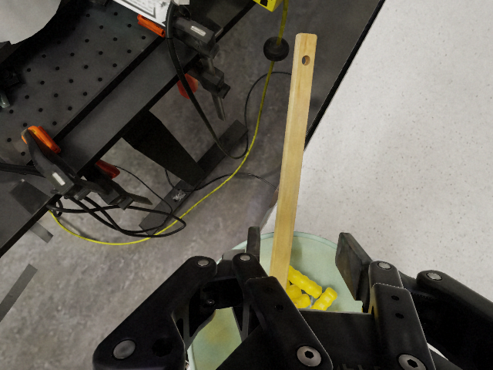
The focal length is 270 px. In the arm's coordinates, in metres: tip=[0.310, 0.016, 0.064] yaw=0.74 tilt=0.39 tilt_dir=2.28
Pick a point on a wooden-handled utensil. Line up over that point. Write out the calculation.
Wooden-handled utensil: pixel (303, 74)
Spot straight below the gripper: (286, 237)
Gap right in the picture ≈ -0.002 m
Gap up in the picture ≈ 0.103 m
Picture right, in the arm's axes = (cos(yaw), sin(yaw)) = (cos(0.74), sin(0.74)) = (0.738, 0.674)
Picture up, in the arm's axes = (-sin(yaw), cos(yaw)) = (-0.674, 0.738)
Move = gap right · picture right + gap up · picture up = -0.002 · (0.738, 0.674) + 0.103 · (-0.674, 0.738) = (-0.071, 0.075) m
Target = tip + move = (0.310, 0.016) + (-0.071, 0.075) = (0.239, 0.091) m
Length of the move = √((-0.071)² + 0.075²) = 0.103 m
Already lined up (within 0.02 m)? 0.103 ≥ 0.02, so no
